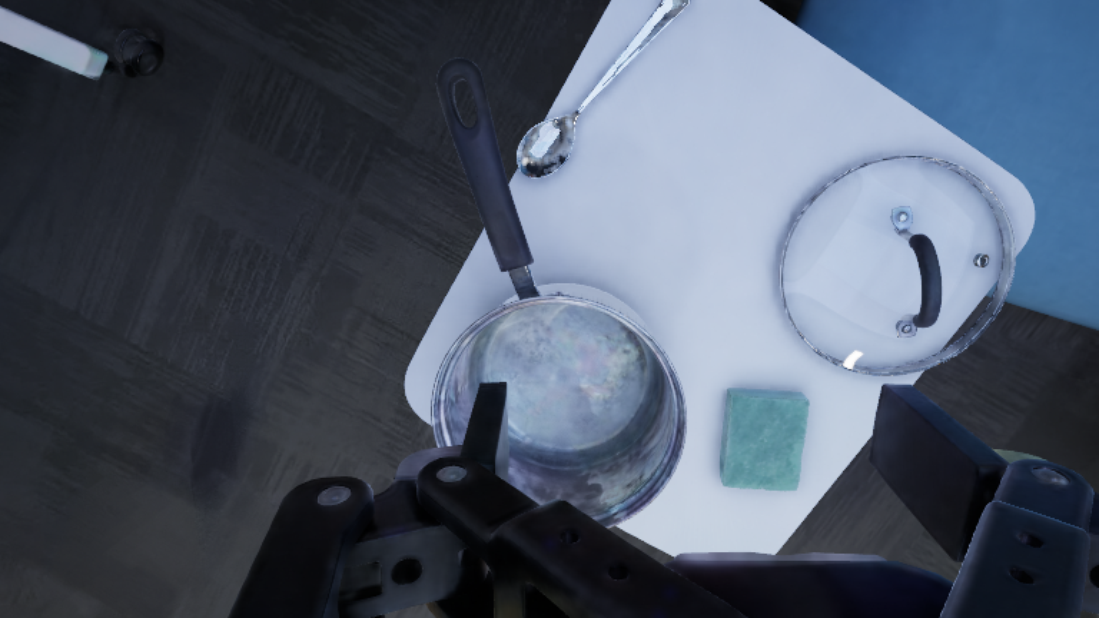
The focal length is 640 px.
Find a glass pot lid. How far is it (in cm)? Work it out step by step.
Position in the image: (902, 238)
Edge pixels: (850, 169), (945, 361)
Apparent size = √((945 − 850)² + (361 − 169)²) = 214 px
Actual size ≈ 16.6 cm
Depth = focal length × actual size ÷ apparent size = 640 × 16.6 ÷ 214 = 49.6 cm
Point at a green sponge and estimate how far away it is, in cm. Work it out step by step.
Position in the image: (769, 464)
Edge pixels: (758, 488), (768, 389)
Apparent size = √((768 − 758)² + (488 − 389)²) = 100 px
Actual size ≈ 8.3 cm
Depth = focal length × actual size ÷ apparent size = 640 × 8.3 ÷ 100 = 53.1 cm
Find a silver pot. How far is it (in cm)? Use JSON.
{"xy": [590, 454], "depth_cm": 54.1}
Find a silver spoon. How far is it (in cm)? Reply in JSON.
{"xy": [551, 149], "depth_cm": 49.0}
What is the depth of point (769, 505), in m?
0.548
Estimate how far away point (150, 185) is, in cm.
117.3
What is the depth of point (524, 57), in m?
1.067
